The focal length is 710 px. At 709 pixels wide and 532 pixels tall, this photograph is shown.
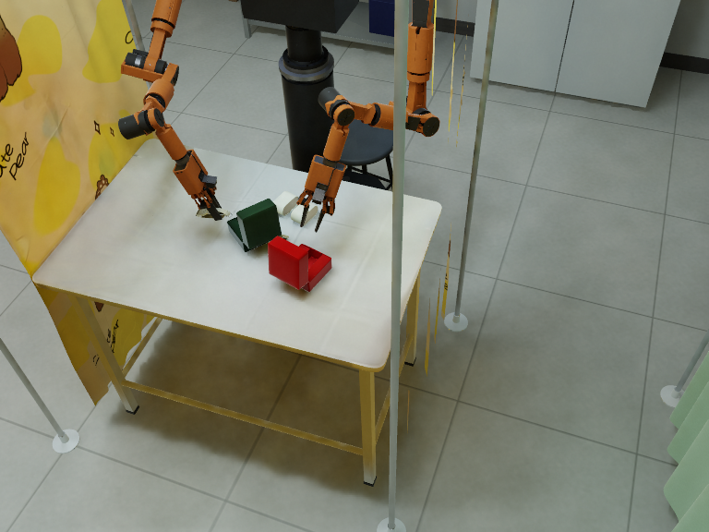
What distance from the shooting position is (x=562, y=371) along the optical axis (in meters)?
2.54

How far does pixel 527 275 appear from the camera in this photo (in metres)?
2.85

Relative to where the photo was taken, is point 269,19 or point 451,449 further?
point 451,449

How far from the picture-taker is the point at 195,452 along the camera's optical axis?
2.37 metres

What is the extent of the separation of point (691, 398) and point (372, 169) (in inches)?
68.04

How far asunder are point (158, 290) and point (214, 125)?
6.248ft

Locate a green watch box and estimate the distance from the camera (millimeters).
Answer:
[266, 223], 1882 millimeters

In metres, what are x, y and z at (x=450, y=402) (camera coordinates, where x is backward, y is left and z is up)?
(-2.467, -0.337, -0.475)

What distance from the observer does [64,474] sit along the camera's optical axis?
2.33 meters

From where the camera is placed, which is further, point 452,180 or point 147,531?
point 452,180

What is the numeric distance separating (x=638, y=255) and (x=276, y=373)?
1552mm

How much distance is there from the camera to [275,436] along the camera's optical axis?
2398 mm

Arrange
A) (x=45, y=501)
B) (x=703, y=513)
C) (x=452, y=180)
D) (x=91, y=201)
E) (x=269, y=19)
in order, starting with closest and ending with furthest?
(x=703, y=513) < (x=269, y=19) < (x=91, y=201) < (x=45, y=501) < (x=452, y=180)

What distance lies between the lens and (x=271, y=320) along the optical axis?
179.6 centimetres

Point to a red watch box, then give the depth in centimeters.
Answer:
[283,265], 177.6 centimeters

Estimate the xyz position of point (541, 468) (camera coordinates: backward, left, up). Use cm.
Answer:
(-229.0, -60.6, -65.7)

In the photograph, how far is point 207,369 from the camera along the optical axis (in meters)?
2.59

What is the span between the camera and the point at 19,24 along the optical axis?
171.4 cm

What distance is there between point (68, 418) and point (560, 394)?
1722 millimetres
